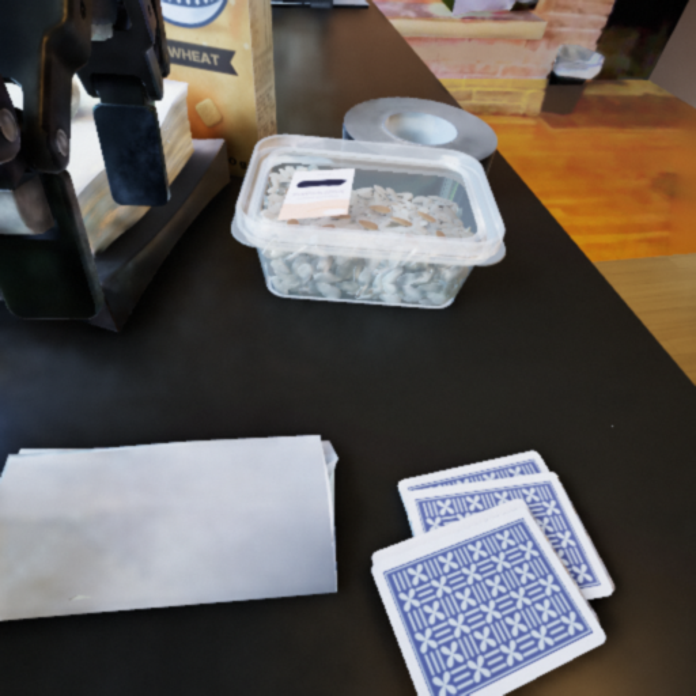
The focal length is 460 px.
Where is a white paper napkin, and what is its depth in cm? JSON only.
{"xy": [49, 541], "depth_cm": 20.8}
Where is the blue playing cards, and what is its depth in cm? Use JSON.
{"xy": [476, 609], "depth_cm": 20.4}
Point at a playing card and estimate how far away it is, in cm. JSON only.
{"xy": [562, 521], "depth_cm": 23.9}
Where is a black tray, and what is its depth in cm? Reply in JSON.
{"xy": [203, 180], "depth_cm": 38.6}
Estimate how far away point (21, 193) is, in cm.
9.1
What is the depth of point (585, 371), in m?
0.321
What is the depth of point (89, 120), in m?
0.324
